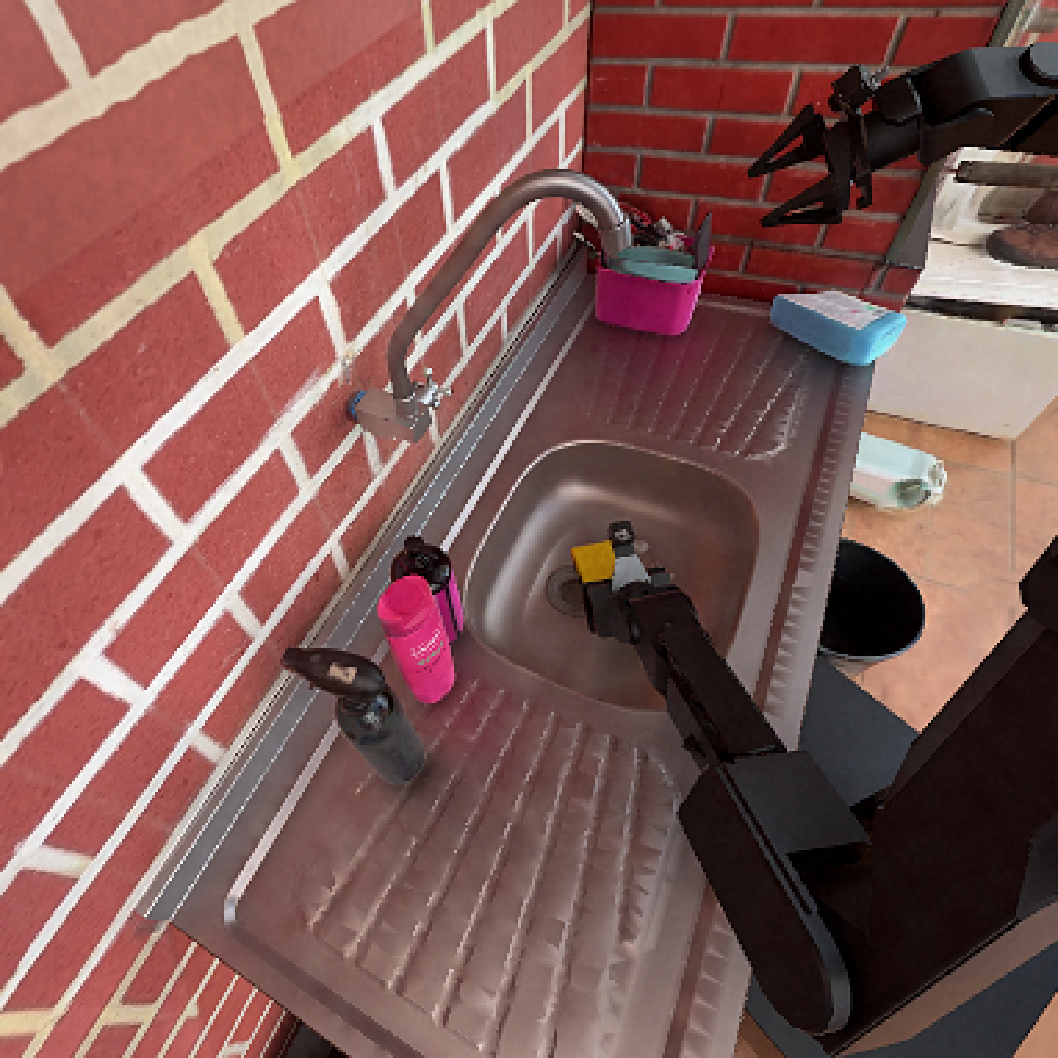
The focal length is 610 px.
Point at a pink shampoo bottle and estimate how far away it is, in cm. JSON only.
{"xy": [414, 624], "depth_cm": 57.2}
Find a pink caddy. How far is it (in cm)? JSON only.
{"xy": [632, 300], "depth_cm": 103.1}
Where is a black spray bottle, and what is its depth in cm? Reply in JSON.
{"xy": [397, 743], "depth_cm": 57.6}
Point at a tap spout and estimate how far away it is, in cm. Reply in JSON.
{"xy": [433, 294], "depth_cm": 50.0}
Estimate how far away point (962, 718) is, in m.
0.319
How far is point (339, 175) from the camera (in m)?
0.524
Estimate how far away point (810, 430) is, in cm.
90.1
